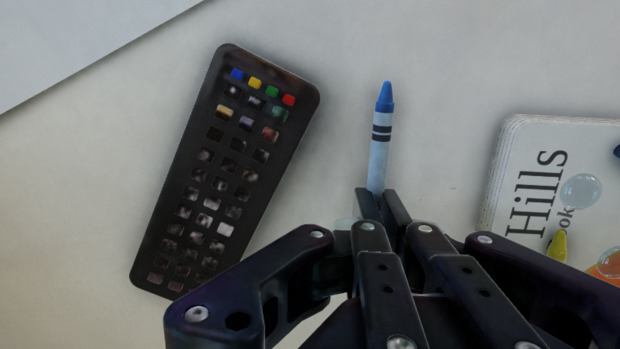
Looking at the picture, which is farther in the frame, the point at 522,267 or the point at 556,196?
the point at 556,196

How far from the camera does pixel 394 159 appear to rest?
18.6 cm

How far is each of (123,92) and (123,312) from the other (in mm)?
134

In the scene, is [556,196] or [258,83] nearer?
[258,83]

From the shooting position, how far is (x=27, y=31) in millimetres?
162

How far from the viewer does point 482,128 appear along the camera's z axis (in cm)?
17.9

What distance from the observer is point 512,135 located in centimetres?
16.7

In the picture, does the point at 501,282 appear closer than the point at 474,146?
Yes

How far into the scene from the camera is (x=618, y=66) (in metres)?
0.168

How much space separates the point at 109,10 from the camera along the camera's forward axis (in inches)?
6.25

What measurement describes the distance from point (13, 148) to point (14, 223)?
0.045 m

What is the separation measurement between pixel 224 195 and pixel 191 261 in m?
0.042

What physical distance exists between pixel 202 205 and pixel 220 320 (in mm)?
100

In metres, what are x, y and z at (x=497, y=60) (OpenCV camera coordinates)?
(0.086, -0.053, 0.167)

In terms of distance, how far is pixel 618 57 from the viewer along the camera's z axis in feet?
0.547

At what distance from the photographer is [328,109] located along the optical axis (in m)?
0.177

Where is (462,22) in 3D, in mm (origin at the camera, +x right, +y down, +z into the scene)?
(68, -68, 162)
